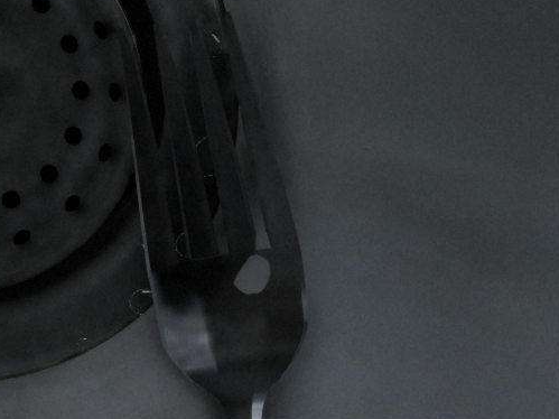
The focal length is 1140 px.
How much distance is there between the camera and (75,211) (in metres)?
0.24

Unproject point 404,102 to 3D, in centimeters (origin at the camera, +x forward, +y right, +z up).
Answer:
(20.6, 2.3, 1.9)

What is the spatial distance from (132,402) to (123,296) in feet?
0.07

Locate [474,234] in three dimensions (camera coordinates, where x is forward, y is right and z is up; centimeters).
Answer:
(21.2, 3.6, -0.5)

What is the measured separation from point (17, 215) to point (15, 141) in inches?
0.61

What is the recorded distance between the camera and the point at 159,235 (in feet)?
0.70

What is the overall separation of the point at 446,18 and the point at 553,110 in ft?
0.08

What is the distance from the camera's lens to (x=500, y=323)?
215mm

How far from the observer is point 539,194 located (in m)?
0.21

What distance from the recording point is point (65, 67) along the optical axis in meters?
0.24

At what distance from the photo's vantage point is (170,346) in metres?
0.22

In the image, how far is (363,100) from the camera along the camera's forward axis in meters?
0.21

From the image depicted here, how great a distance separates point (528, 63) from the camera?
20.2 centimetres
